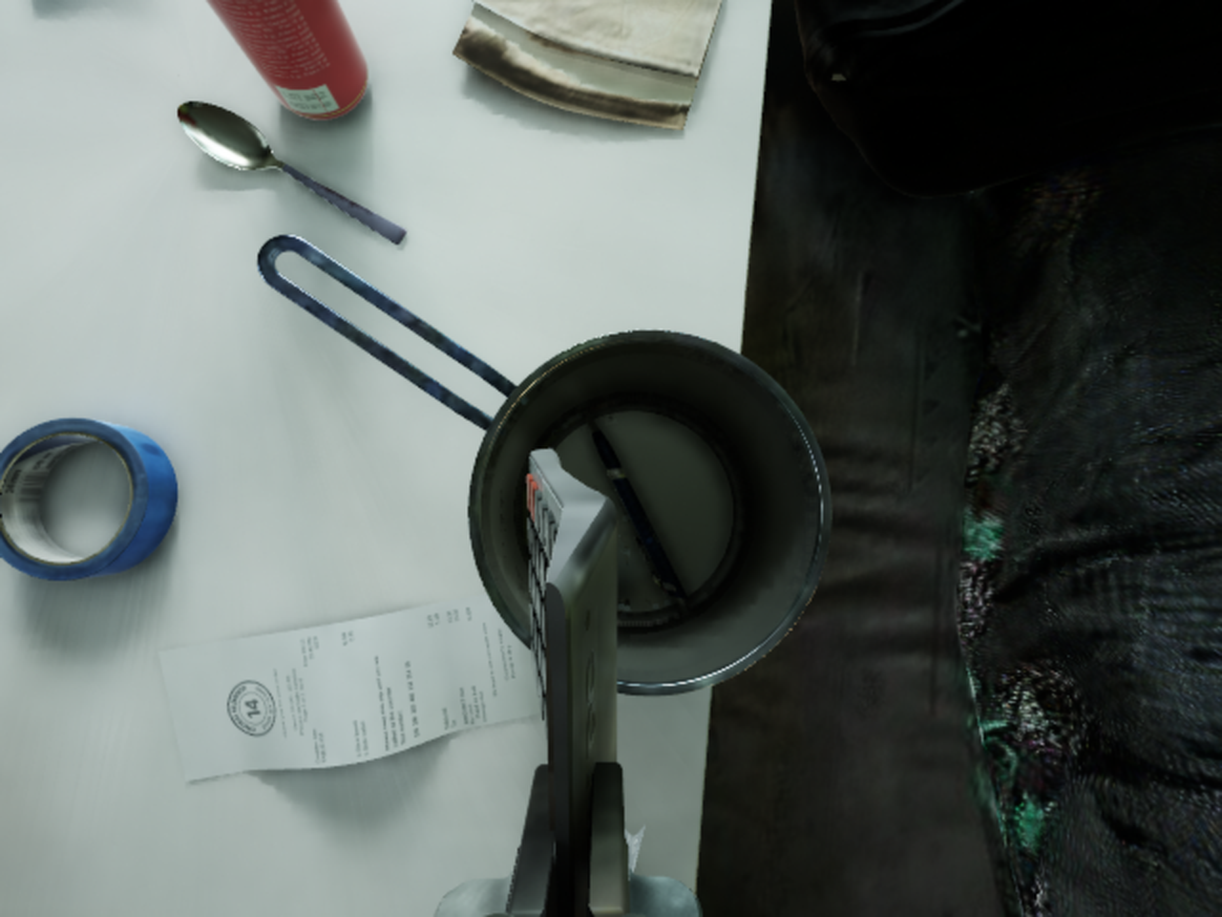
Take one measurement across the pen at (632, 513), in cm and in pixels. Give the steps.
Actual span ≈ 13.8 cm
Opposite edges: (586, 419), (683, 614)
Apparent span = √((683 − 586)² + (614 − 419)²) = 218 px
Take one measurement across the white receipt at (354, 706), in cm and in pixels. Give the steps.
Actual span ≈ 8.1 cm
Opposite edges: (339, 622), (364, 762)
Apparent span = √((364 − 339)² + (762 − 622)²) = 142 px
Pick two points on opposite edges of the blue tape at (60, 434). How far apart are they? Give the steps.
Actual span ≈ 9.3 cm
Opposite edges: (88, 418), (88, 576)
Apparent span = 576 − 418 = 158 px
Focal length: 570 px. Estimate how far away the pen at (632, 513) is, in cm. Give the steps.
Depth = focal length × actual span ÷ apparent span = 570 × 13.8 ÷ 218 = 36.1 cm
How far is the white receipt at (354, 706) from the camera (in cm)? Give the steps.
Depth = focal length × actual span ÷ apparent span = 570 × 8.1 ÷ 142 = 32.5 cm
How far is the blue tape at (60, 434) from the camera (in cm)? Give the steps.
Depth = focal length × actual span ÷ apparent span = 570 × 9.3 ÷ 158 = 33.6 cm
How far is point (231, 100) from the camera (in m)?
0.390
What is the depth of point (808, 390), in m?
0.605
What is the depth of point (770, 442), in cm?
31.2
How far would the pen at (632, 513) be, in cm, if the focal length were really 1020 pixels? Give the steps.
Depth = focal length × actual span ÷ apparent span = 1020 × 13.8 ÷ 218 = 64.6 cm
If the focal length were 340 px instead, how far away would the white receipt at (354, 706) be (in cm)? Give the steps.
Depth = focal length × actual span ÷ apparent span = 340 × 8.1 ÷ 142 = 19.4 cm
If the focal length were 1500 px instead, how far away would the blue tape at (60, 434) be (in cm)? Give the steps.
Depth = focal length × actual span ÷ apparent span = 1500 × 9.3 ÷ 158 = 88.3 cm
